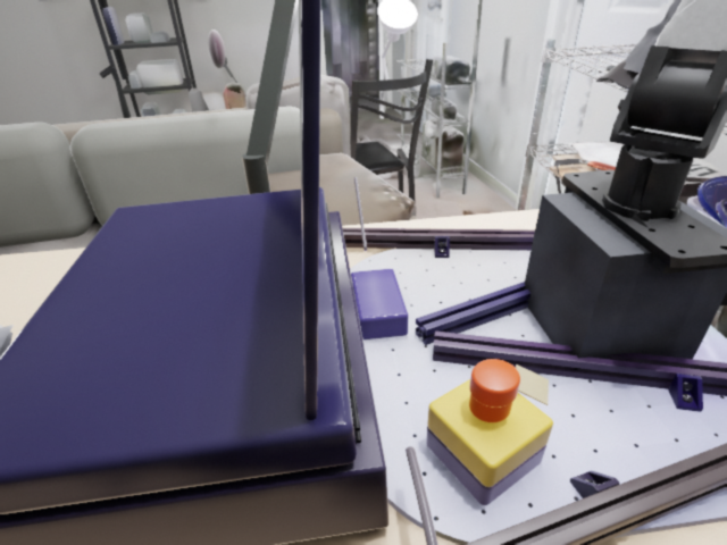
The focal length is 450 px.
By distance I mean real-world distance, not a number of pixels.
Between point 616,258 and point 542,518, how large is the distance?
0.233 meters

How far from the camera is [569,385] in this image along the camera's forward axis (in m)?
0.487

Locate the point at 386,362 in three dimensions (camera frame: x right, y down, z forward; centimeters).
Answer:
(2.7, 10.4, 52.3)

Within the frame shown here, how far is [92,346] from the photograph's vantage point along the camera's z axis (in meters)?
0.382

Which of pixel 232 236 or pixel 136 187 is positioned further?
pixel 136 187

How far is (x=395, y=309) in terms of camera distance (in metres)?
0.548

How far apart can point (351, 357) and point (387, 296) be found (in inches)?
6.53

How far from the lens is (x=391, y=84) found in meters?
1.985

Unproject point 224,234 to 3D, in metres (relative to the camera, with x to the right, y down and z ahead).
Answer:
(-0.165, -0.045, 0.540)

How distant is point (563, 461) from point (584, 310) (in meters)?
0.150

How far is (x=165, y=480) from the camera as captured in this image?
0.304 m

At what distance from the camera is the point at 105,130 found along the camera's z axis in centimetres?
143.3

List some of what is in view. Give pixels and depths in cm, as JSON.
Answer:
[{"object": "dark blue box", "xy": [214, 340], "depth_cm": 38.1}]

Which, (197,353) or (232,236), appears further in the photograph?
(232,236)

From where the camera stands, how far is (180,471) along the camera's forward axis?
301mm

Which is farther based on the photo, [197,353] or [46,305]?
[46,305]

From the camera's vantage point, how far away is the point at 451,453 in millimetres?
394

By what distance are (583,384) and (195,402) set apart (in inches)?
15.44
